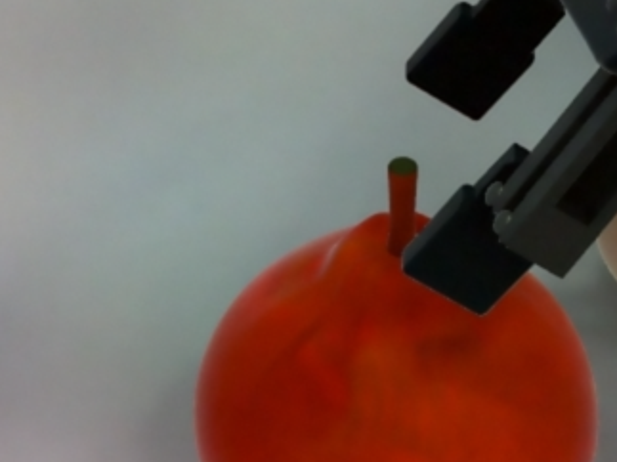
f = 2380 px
camera-to-surface at <182, 230> distance - 60.2 cm
camera distance the surface at <170, 262> minus the surface at <432, 346> - 13.4 cm
distance between the surface at <165, 21> and the round red fruit at <425, 407> - 25.0 cm
the round red fruit at <425, 407> camera range - 45.5 cm
sensor-to-surface at <148, 432> distance - 54.4 cm
foreground pick, the surface at <86, 461> vs the surface at <63, 0> - the surface at <86, 461>
